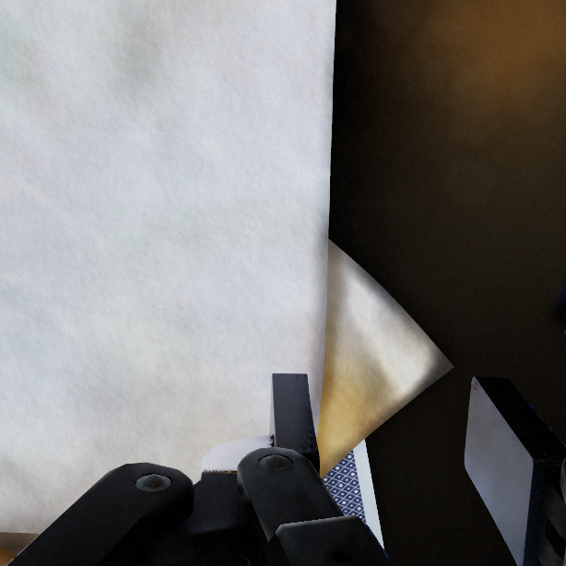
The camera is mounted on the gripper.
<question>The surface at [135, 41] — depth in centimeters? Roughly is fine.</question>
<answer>22cm</answer>
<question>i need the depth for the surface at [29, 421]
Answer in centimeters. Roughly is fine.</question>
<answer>24cm</answer>
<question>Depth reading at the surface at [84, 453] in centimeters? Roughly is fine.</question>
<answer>25cm</answer>
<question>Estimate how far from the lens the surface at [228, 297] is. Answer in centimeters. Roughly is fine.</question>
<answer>24cm</answer>
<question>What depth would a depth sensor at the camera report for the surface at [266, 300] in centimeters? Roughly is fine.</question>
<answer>24cm</answer>
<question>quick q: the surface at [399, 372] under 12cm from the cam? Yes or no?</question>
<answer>no</answer>
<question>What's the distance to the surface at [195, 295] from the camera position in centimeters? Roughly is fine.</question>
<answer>24cm</answer>
